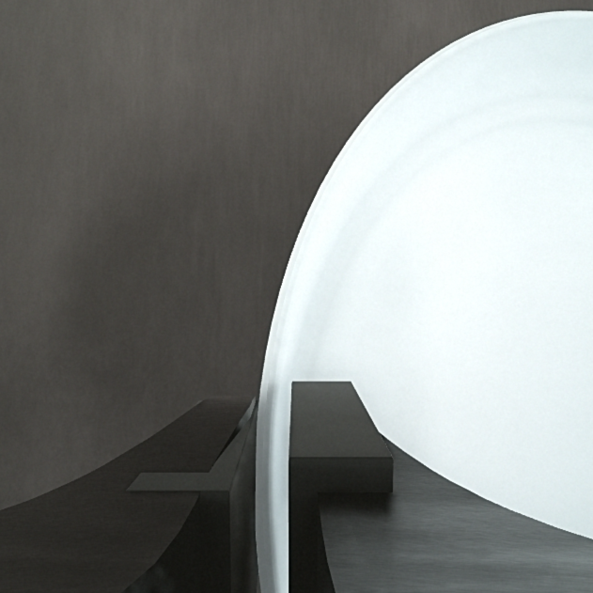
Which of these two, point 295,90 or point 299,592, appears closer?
point 299,592

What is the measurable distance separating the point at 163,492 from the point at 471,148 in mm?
113

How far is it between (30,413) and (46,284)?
0.124 ft

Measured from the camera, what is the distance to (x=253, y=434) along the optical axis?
0.09 metres

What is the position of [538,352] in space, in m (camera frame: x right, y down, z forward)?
(0.048, 0.011, 0.142)

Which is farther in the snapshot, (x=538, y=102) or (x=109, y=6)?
(x=109, y=6)

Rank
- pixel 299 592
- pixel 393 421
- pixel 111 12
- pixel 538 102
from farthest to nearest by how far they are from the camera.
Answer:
pixel 111 12 > pixel 538 102 > pixel 393 421 > pixel 299 592

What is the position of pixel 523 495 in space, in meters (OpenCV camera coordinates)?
(0.042, 0.037, 0.132)

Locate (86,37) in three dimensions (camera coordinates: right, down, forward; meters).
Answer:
(-0.068, -0.085, 0.231)

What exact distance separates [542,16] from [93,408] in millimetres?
155

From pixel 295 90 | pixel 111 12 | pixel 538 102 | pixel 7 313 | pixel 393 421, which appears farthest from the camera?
pixel 295 90

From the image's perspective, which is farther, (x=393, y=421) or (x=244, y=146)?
(x=244, y=146)

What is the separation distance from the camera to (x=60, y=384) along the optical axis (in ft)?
0.67

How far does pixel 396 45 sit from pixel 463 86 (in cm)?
15.8

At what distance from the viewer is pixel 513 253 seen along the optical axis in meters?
0.15

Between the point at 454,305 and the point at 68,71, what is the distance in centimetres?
15.5

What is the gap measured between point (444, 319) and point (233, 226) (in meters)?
0.12

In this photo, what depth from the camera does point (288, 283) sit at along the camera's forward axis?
100 mm

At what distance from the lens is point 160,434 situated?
73 millimetres

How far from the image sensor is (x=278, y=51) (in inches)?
10.23

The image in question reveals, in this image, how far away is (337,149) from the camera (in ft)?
0.86

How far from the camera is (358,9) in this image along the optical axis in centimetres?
27.9

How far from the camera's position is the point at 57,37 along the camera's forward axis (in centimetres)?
22.6
